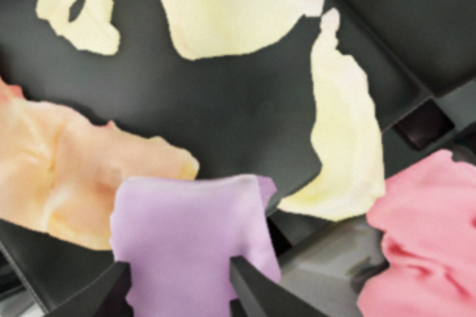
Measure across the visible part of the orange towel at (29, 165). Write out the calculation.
True size ~ 14.9 cm
Edge pixels: (0, 218), (64, 106)
Apparent size = sqrt((64 - 0)**2 + (218 - 106)**2) = 129 px
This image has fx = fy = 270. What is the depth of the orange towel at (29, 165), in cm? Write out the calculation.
Distance from the camera = focal length * true size / apparent size = 270 * 14.9 / 129 = 31.2 cm
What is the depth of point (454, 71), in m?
0.217
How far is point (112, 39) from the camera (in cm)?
28.8
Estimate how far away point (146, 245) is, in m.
0.091
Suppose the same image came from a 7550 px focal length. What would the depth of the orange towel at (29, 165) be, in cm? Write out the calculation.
Distance from the camera = focal length * true size / apparent size = 7550 * 14.9 / 129 = 872.1 cm
